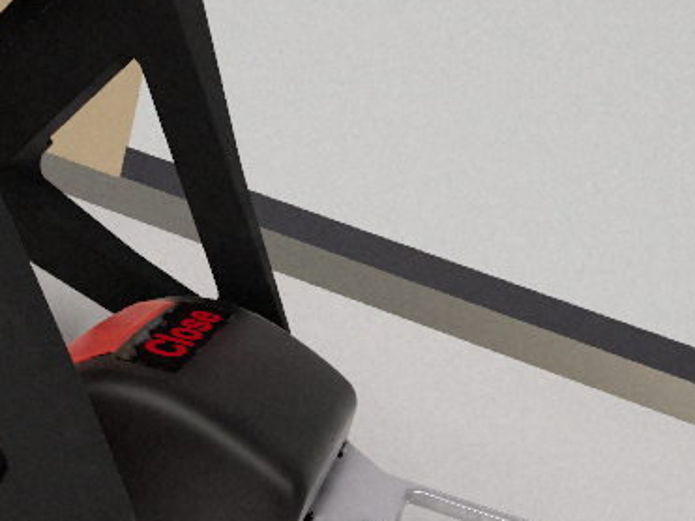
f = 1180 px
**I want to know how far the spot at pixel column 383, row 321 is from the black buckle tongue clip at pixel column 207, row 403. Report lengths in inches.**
6 in

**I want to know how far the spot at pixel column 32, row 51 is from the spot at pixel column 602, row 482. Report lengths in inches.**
6 in

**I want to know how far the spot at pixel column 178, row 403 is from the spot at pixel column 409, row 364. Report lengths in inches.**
5 in

